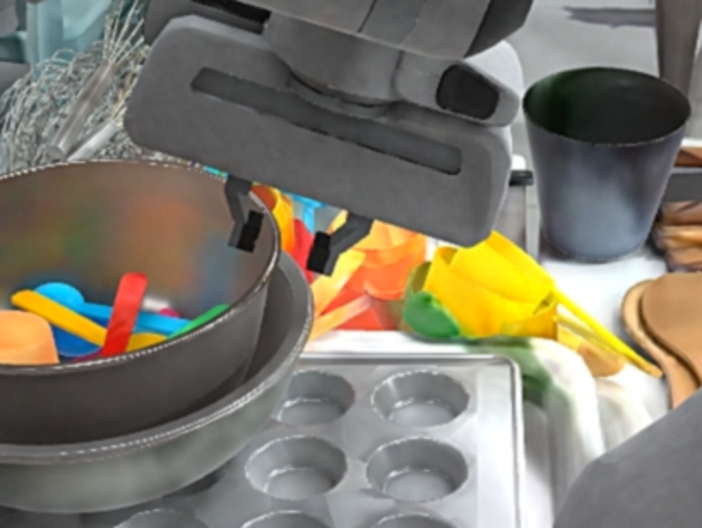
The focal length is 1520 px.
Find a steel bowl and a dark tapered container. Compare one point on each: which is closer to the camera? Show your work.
Steel bowl: at (112, 486), depth ≈ 77.6 cm
Dark tapered container: at (591, 132), depth ≈ 121.0 cm
Compare the depths: 77.6 < 121.0
Closer: steel bowl
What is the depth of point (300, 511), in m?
0.848
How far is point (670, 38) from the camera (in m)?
2.599
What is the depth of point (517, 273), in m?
0.991
